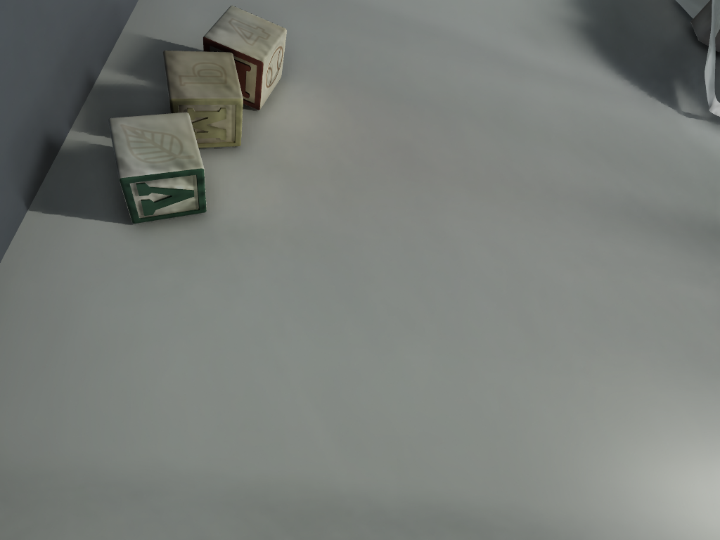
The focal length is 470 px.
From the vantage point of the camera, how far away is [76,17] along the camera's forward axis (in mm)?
196

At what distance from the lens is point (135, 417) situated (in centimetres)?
16.0

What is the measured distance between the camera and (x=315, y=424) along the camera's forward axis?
174mm

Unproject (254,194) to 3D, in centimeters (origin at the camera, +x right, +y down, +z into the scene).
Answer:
(-4.9, -3.5, 21.6)

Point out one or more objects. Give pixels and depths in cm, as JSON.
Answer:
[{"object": "wooden alphabet block", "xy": [217, 124], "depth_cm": 21.1}]

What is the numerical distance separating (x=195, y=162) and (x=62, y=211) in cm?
6.1

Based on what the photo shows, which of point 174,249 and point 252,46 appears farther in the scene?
point 252,46

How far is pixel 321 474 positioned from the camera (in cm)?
16.6

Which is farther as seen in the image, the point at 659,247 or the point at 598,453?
the point at 659,247

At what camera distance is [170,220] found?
0.20 m

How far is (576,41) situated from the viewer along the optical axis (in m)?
0.36

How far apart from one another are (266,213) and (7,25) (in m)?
0.11

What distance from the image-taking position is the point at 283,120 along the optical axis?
24.3 centimetres

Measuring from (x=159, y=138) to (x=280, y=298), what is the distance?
7.8cm

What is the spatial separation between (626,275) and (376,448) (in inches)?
6.65

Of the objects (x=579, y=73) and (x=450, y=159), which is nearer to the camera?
(x=450, y=159)

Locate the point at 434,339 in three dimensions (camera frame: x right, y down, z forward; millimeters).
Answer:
(32, 30, 203)

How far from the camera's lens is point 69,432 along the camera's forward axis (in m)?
0.15
